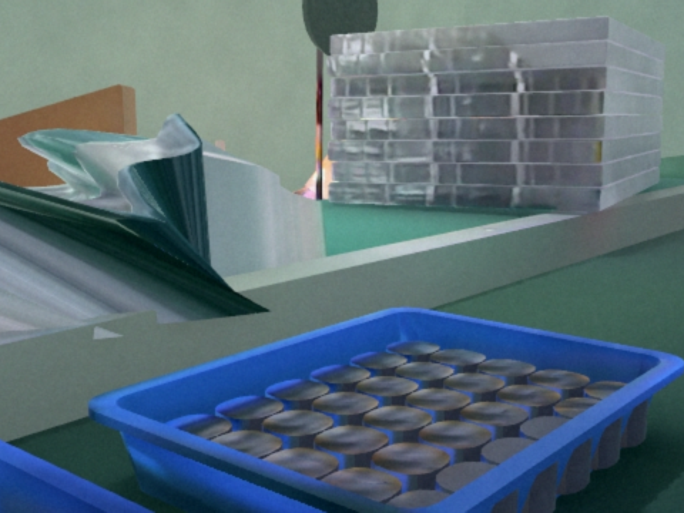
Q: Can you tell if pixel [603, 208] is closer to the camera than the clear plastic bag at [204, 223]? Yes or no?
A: No.
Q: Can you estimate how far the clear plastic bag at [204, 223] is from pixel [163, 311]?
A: In the real scene, pixel [163, 311] and the clear plastic bag at [204, 223] are separated by 8 cm, point to point.
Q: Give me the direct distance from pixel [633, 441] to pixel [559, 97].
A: A straight line from pixel [633, 441] to pixel [559, 97] would be 55 cm long.
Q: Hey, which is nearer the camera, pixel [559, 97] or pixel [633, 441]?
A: Between pixel [633, 441] and pixel [559, 97], the nearer to the camera turns out to be pixel [633, 441].
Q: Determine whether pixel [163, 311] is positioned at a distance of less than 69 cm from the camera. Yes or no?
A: Yes.
